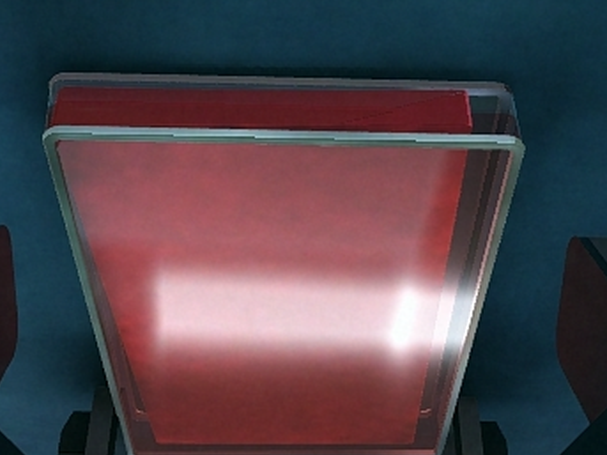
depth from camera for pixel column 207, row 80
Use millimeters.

153 millimeters

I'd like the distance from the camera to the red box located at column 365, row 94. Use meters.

0.152 meters

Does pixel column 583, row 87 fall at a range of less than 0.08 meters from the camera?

No

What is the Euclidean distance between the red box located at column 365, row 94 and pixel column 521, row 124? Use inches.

1.2 inches

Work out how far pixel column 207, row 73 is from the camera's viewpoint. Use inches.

6.1 inches

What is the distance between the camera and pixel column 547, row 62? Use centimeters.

15.1 centimeters

